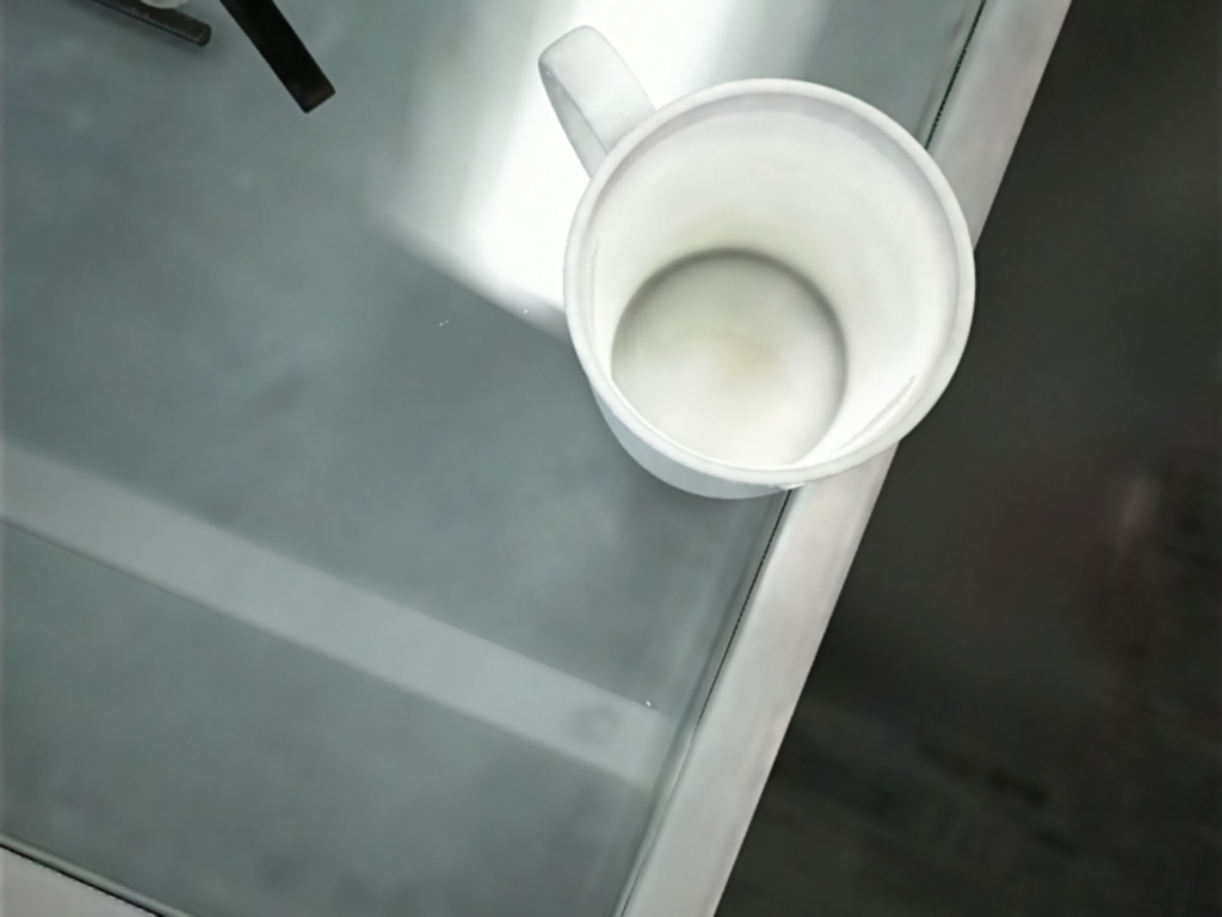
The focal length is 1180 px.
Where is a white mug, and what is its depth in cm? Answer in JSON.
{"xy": [788, 303], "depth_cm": 36.9}
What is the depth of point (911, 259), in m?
0.286
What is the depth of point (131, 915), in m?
0.368
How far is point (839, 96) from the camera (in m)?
0.259
